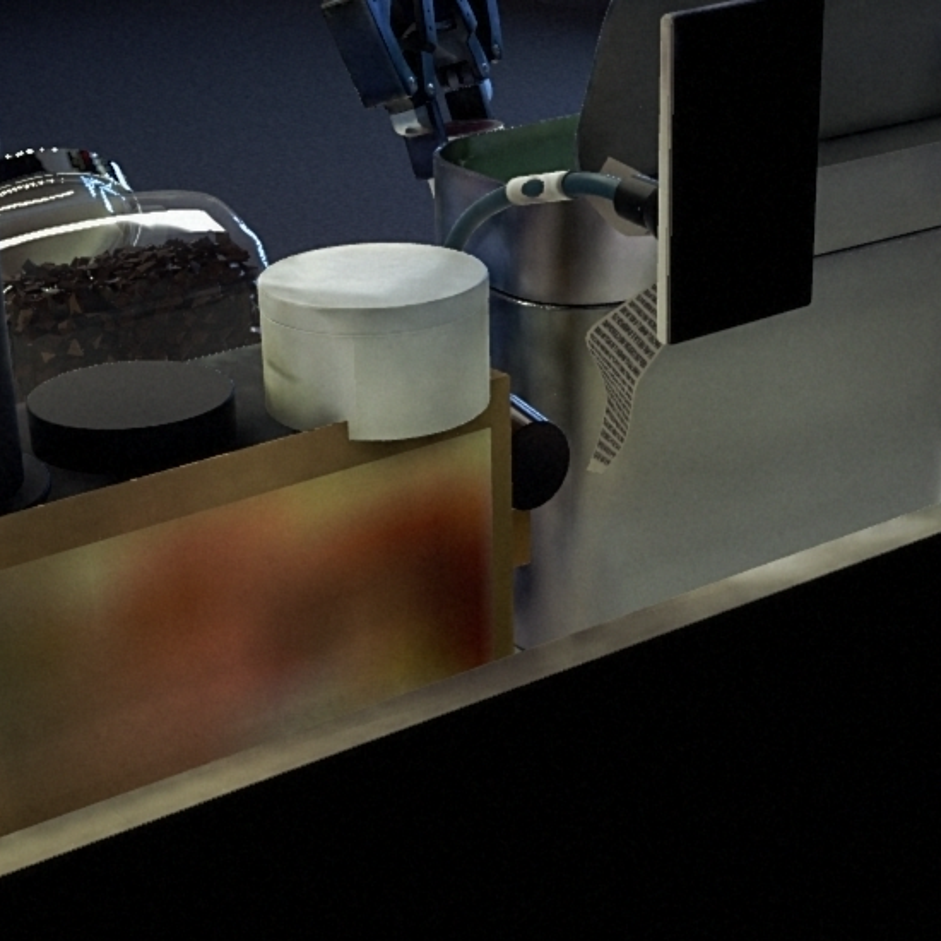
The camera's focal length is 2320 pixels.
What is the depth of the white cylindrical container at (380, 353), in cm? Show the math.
True span ≈ 7.5 cm
Edge pixels: (261, 342), (489, 342)
Span in the image = 489 - 261 = 228 px
Depth = focal length * true span / span in the image = 2320 * 7.5 / 228 = 76.3 cm
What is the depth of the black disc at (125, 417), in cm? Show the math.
True span ≈ 6.7 cm
Edge pixels: (27, 417), (236, 417)
Span in the image = 236 - 27 = 209 px
Depth = focal length * true span / span in the image = 2320 * 6.7 / 209 = 74.4 cm
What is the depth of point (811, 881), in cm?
97.9
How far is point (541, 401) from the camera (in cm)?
98.6
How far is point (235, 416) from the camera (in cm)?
75.9
